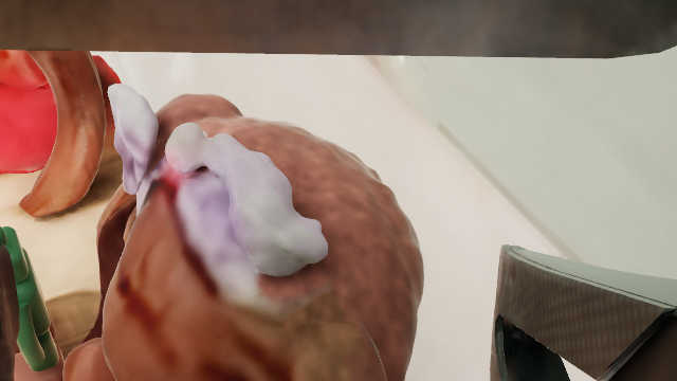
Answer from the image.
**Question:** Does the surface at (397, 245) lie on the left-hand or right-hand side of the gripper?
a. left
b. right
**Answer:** b.

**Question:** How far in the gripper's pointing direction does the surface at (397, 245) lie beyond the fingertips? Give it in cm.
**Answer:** 0.7 cm.

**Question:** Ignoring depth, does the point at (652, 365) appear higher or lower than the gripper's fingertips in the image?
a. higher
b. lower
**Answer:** b.

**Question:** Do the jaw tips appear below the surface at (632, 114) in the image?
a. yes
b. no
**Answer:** a.

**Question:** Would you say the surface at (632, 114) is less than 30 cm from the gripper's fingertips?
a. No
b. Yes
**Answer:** b.

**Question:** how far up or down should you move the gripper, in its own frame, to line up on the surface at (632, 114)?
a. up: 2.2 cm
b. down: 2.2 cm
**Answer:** b.

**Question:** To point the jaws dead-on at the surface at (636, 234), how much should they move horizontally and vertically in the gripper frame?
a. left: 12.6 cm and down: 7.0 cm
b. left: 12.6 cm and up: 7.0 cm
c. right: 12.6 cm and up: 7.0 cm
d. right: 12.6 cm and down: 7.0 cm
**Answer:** d.

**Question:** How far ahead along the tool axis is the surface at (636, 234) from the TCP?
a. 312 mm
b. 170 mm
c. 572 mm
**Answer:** b.

